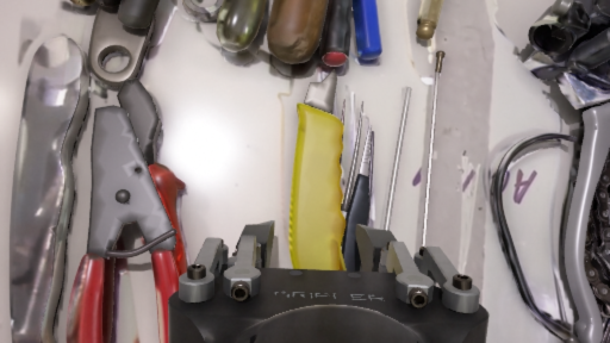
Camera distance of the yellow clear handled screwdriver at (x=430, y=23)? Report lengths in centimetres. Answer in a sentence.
The yellow clear handled screwdriver at (x=430, y=23) sits about 28.5 centimeters away.
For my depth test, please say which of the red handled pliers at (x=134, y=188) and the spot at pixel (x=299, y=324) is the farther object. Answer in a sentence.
That's the red handled pliers at (x=134, y=188).
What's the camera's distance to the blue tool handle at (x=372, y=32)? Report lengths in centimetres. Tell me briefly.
Roughly 27.2 centimeters.
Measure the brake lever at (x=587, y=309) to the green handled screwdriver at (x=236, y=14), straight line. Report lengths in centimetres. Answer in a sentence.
It comes to 28.3 centimeters.
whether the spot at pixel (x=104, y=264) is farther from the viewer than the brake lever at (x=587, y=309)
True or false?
false
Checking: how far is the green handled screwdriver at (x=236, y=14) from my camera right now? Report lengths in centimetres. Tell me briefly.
About 25.0 centimeters from the camera.
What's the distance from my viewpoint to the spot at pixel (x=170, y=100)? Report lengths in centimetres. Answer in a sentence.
It's roughly 26.1 centimeters from the lens.
